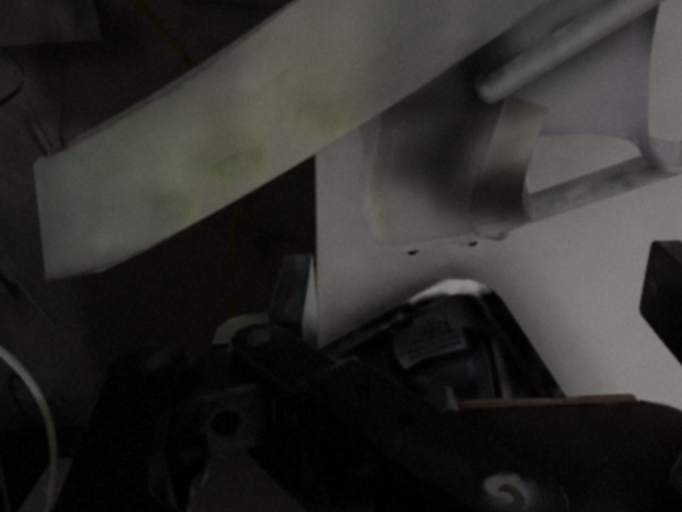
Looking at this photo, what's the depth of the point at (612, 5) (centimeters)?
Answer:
Looks like 16.4 cm.
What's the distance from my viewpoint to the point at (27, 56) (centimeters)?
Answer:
Approximately 104.1 cm.
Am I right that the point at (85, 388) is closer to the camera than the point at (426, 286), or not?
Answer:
No
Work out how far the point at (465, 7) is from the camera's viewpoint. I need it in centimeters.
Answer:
Depth: 15.9 cm.
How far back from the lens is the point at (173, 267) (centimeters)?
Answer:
It's 118.8 cm away.
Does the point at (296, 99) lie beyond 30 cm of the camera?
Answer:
No
